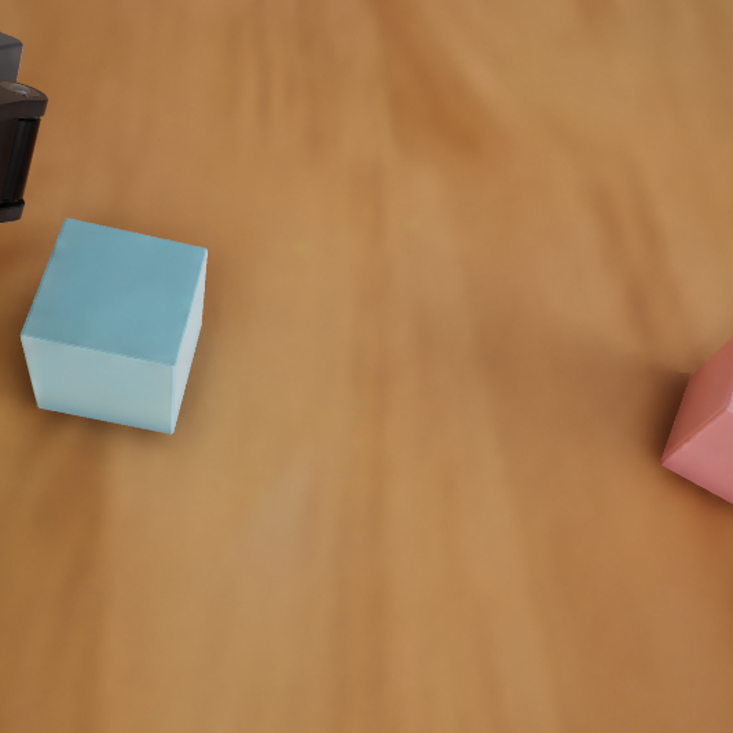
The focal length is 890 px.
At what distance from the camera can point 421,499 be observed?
20.0cm

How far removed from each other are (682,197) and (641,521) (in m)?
0.109

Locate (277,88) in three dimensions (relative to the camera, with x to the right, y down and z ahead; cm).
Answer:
(-2.6, -8.0, 25.6)

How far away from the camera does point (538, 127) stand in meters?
0.270

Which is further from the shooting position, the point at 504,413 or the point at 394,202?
the point at 394,202

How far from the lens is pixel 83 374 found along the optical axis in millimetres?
177

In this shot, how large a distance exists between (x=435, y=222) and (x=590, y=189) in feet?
0.170

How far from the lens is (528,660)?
0.187 metres

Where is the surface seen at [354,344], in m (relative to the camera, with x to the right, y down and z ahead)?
(-0.003, -0.005, 0.217)

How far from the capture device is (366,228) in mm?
236

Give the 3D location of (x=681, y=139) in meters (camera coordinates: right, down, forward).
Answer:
(0.098, -0.071, 0.280)

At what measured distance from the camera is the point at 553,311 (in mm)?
235

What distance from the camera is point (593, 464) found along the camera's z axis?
0.214 meters

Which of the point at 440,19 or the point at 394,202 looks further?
the point at 440,19

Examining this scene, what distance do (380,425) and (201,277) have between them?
5.5cm

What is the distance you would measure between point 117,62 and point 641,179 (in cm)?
15.6

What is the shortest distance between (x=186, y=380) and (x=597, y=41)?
18.8 centimetres

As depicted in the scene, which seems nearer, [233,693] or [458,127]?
[233,693]

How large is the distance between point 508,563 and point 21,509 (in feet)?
0.342

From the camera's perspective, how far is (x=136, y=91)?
24.5 centimetres

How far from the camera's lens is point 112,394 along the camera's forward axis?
0.598 ft

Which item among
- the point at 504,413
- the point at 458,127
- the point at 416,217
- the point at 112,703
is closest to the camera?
the point at 112,703

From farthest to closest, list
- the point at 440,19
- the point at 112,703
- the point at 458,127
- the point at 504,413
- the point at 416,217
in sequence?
the point at 440,19 > the point at 458,127 > the point at 416,217 > the point at 504,413 > the point at 112,703
